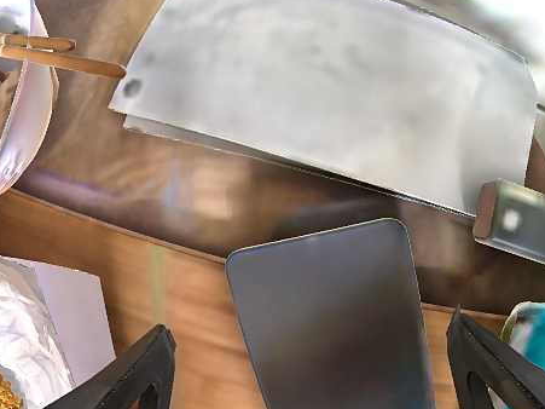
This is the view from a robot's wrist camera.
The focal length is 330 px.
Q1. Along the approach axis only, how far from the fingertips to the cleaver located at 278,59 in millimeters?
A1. The cleaver located at 278,59 is 96 millimeters ahead.

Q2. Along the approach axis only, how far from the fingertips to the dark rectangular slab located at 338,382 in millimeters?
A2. The dark rectangular slab located at 338,382 is 11 millimeters ahead.

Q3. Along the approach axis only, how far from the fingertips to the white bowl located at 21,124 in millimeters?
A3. The white bowl located at 21,124 is 42 millimeters ahead.

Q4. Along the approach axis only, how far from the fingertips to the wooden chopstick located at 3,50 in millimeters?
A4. The wooden chopstick located at 3,50 is 49 millimeters ahead.

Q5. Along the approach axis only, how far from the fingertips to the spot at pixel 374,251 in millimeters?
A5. The spot at pixel 374,251 is 41 millimeters ahead.

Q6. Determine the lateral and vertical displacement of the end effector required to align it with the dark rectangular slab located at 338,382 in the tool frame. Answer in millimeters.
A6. In gripper coordinates, pointing the fingers straight at the dark rectangular slab located at 338,382 calls for a shift of 12 millimeters right and 47 millimeters down.

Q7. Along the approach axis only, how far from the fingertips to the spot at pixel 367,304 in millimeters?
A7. The spot at pixel 367,304 is 30 millimeters ahead.

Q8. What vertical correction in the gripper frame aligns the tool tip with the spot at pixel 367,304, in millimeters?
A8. The up/down move of the end effector in its own frame that lines it up with the spot at pixel 367,304 is 16 millimeters down.

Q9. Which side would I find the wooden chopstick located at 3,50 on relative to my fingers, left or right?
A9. It's left for the wooden chopstick located at 3,50.

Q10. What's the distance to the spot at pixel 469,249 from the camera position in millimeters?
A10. 157 millimeters.

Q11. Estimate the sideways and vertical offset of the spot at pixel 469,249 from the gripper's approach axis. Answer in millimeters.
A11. To center the spot at pixel 469,249 on the tool axis, the gripper moves 80 millimeters right and 11 millimeters down.

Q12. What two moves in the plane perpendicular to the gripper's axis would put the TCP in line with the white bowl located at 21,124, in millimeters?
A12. To line the gripper up with the white bowl located at 21,124 in its own frame, it should move 124 millimeters left and 67 millimeters up.

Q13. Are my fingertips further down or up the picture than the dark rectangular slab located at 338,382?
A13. In the picture, the fingertips appear further up.

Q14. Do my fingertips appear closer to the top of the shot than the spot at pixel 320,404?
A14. Yes.

